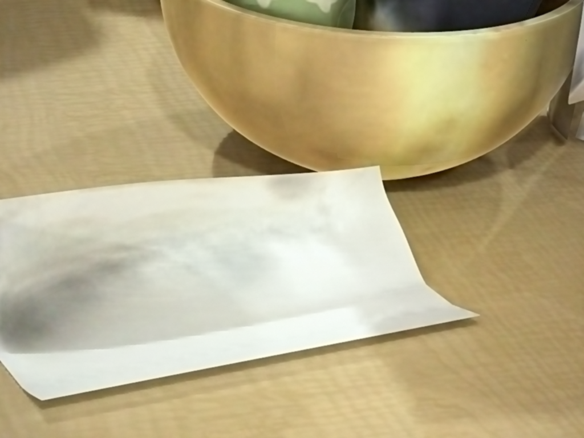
1. What's the z-distance of the point at 100,374 from the camera (centimetres)? No need to be exact. Leave out the unit.
103
2. distance from camera to the point at 340,198 (centimetres)? No need to be exact. Leave out the unit.
114
3. please estimate depth for the point at 350,315
(Unit: centimetres) No need to be exact. Leave out the unit.
110
4. Given the point at 542,372 and the point at 247,122, return the one farther from the camera.
point at 247,122
5. What is the depth value of the point at 308,93 (centimetres)? No need to be exact. Leave out the unit.
117
6. Distance, the wooden bowl at 297,97 to the point at 350,315 (centimetres)? No need to be exact. Leave out the unit.
15
7. Would the wooden bowl at 297,97 be more than 200cm from the camera in this shot?
no
8. Next, the distance between the point at 100,374 and the point at 308,93. (Unit: centimetres) No need to be exact. Leave out the unit.
24
